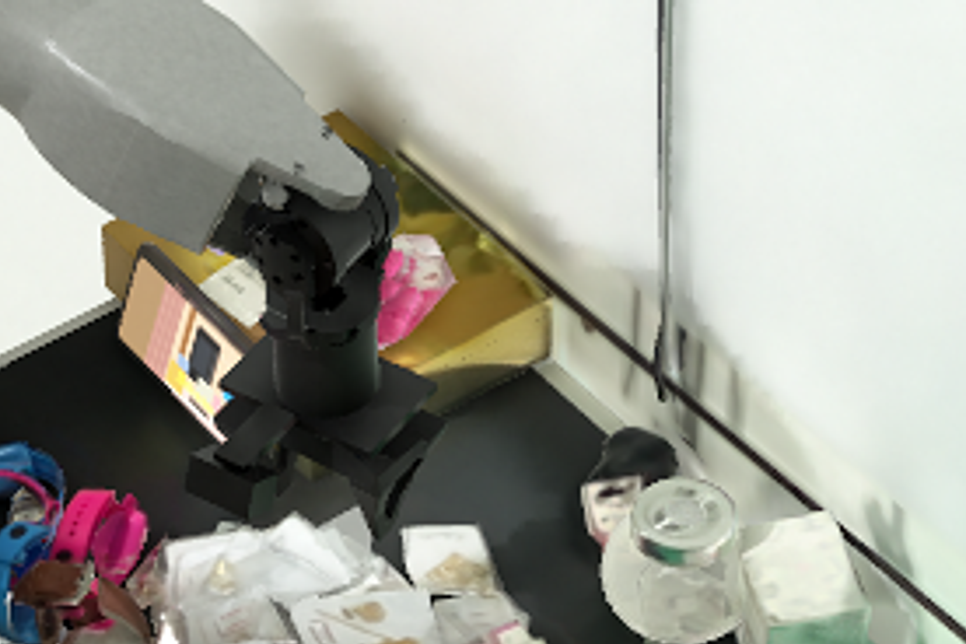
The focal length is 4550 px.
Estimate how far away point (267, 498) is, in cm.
244.7
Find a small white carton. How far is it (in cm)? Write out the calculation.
Position in the image: (792, 614)
Endpoints: (742, 614), (856, 574)
Apparent span = √((856 - 742)² + (614 - 574)²) = 121 px
True span ≈ 6.9 cm
Depth = focal length × true span / apparent span = 4550 × 6.9 / 121 = 259.5 cm
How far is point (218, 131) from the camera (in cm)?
235.5
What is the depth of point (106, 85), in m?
2.351
